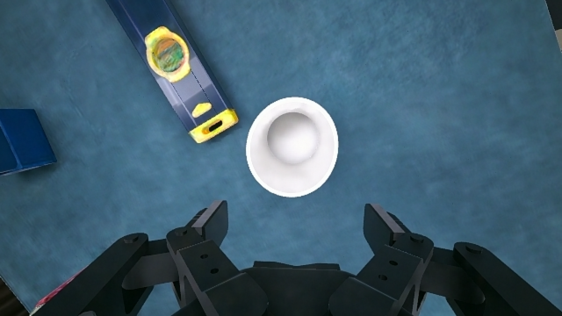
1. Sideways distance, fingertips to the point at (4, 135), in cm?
Left: 28.5 cm.
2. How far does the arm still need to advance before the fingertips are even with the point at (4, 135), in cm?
7.1 cm.
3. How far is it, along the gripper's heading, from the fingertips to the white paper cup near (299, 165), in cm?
9.3 cm.
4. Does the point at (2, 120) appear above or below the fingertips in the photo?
Above.
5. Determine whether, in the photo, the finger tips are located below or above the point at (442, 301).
Above.
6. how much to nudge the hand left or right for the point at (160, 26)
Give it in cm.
Left: 12.4 cm.
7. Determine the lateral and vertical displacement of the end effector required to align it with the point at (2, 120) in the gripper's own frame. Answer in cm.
Left: 28.6 cm / up: 5.6 cm.
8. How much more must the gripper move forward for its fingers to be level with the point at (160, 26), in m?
0.084 m.
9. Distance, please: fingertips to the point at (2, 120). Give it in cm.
30.1 cm.
